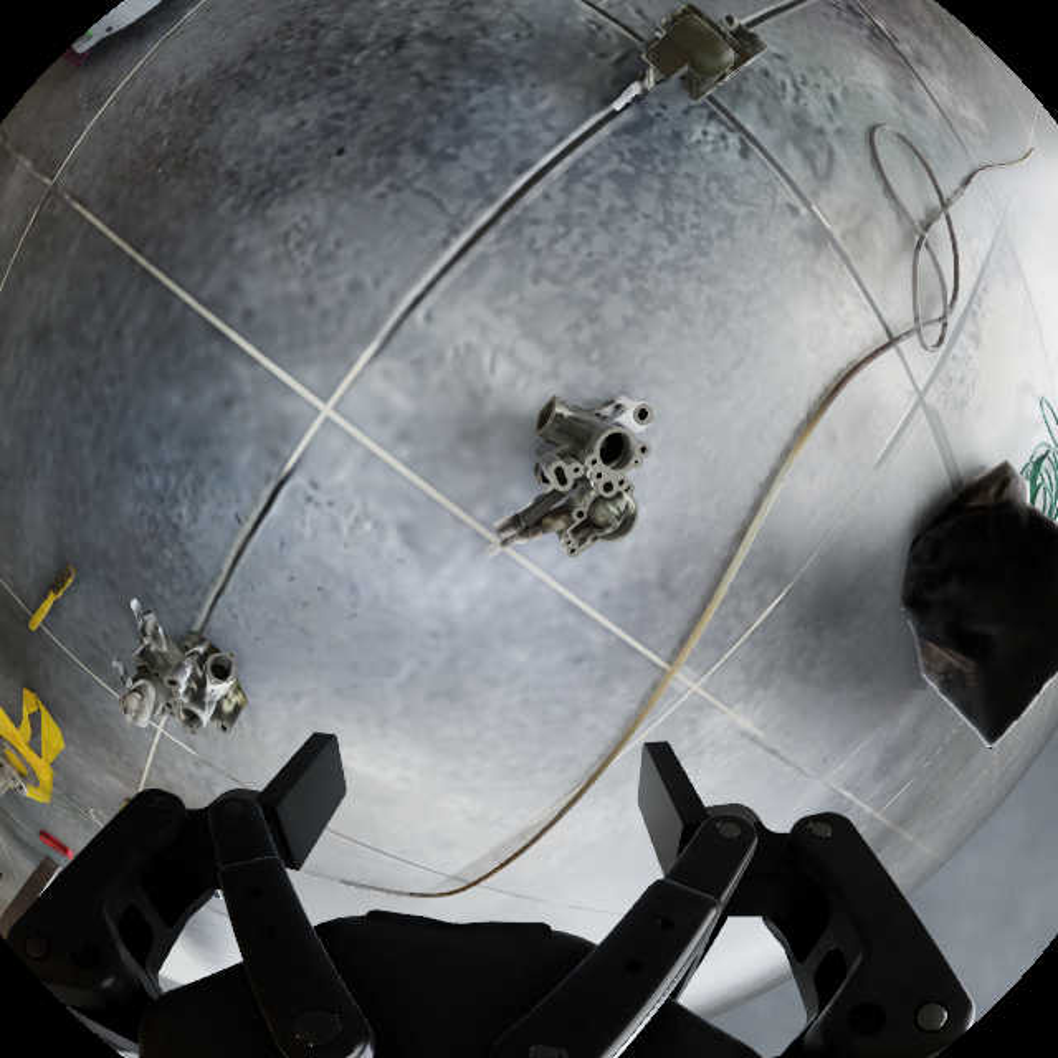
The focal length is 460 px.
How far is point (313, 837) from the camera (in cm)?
8.9
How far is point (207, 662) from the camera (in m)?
0.308
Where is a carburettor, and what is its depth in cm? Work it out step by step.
Location: (599, 513)
Opposite edges: (532, 467), (636, 502)
Apparent size = √((636 − 532)² + (502 − 467)²) = 110 px
Real size ≈ 7.7 cm
Distance from the camera = focal length × real size ÷ apparent size = 460 × 7.7 ÷ 110 = 32.2 cm
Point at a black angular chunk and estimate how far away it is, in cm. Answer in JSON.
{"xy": [976, 546], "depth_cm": 33.1}
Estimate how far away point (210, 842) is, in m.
0.062
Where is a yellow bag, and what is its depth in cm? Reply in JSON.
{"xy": [52, 731], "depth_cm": 34.6}
